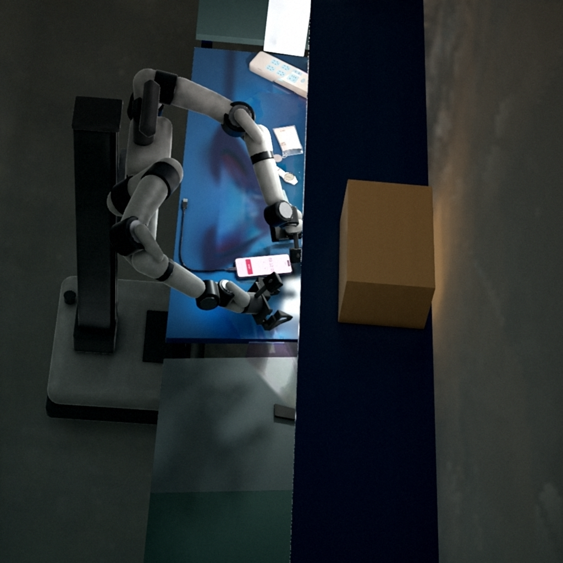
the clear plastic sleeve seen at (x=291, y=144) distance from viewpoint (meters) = 4.73
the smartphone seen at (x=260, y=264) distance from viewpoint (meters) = 4.46
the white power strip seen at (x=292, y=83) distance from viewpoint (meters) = 4.87
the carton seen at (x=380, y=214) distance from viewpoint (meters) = 3.58
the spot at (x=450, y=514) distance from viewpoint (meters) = 3.15
